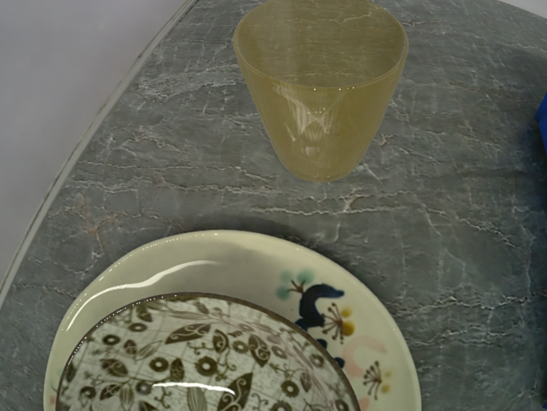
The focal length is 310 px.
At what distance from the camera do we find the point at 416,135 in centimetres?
20.6

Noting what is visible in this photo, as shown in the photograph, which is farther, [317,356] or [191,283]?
[191,283]

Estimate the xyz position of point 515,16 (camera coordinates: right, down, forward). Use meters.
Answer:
(0.326, -0.222, 0.264)

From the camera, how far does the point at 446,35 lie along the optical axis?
252 millimetres

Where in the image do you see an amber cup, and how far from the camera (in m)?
(316, 75), 0.192 m

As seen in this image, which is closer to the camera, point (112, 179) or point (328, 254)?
point (328, 254)

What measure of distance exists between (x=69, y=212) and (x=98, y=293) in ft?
0.29

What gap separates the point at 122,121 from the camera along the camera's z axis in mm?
240

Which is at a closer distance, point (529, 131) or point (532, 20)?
point (529, 131)

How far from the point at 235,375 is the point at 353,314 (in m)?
0.06

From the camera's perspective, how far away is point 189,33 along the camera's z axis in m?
0.29

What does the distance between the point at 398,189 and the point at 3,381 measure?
0.32 metres

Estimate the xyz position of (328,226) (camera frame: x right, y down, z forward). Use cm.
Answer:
(3.3, 1.3, 18.4)

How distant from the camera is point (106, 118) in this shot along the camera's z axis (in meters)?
0.24

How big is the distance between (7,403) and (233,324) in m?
0.20

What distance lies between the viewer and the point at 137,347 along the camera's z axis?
0.12 meters

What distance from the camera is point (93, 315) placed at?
0.15 m

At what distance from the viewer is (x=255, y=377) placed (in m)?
0.13
